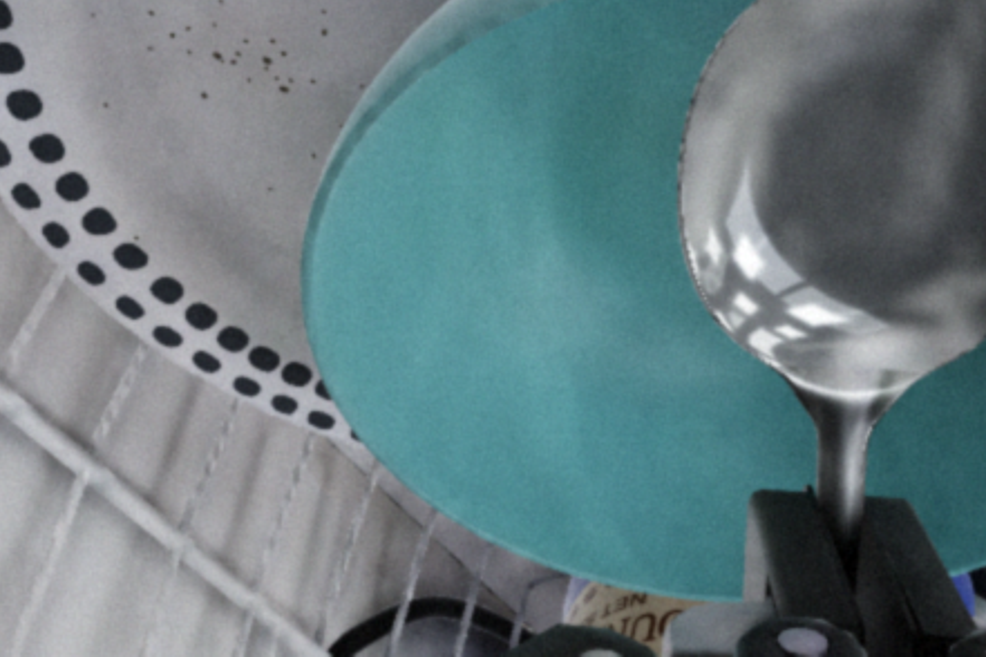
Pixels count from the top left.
(1) the white dish rack @ [175, 537] less than 20 cm from the end effector fingertips
Solution: no
